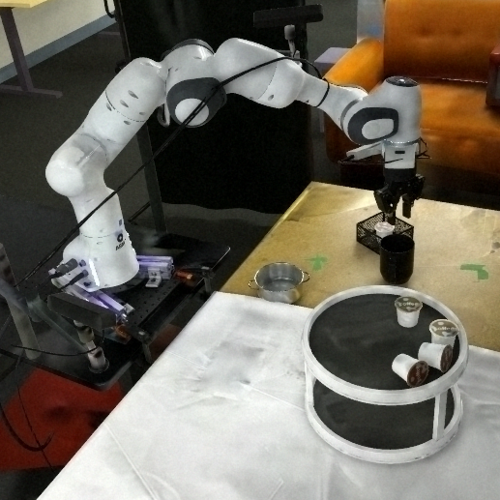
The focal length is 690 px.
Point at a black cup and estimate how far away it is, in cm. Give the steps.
Pixel: (392, 266)
Edges: (397, 234), (397, 285)
Span in the image = 285 - 234 = 51 px
Actual span ≈ 12.7 cm
Distance from the camera = focal length · actual span / span in the image = 690 · 12.7 / 51 = 171.8 cm
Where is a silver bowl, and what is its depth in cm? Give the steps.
Pixel: (278, 280)
Edges: (257, 271), (301, 293)
Span in the image = √((301 - 257)² + (293 - 271)²) = 49 px
Actual span ≈ 12.6 cm
Distance from the camera = focal length · actual span / span in the image = 690 · 12.6 / 49 = 177.4 cm
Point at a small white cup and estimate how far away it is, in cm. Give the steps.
Pixel: (410, 308)
Edges: (407, 295), (412, 326)
Span in the image = √((412 - 407)² + (326 - 295)²) = 31 px
Actual span ≈ 6.1 cm
Distance from the camera = focal length · actual span / span in the image = 690 · 6.1 / 31 = 135.8 cm
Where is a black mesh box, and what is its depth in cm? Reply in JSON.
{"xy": [360, 237], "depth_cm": 188.6}
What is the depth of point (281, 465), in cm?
131.1
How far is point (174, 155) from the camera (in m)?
3.359
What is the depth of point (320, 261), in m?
1.832
